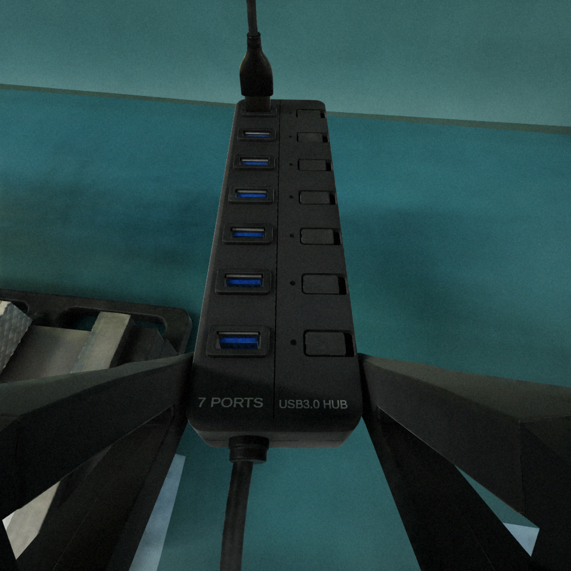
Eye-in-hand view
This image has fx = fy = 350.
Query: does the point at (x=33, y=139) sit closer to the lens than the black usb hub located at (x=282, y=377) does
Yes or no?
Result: no
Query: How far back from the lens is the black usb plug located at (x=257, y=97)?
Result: 0.164m, roughly.
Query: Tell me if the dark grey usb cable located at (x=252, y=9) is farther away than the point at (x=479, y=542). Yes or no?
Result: yes
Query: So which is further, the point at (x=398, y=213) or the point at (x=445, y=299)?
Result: the point at (x=398, y=213)
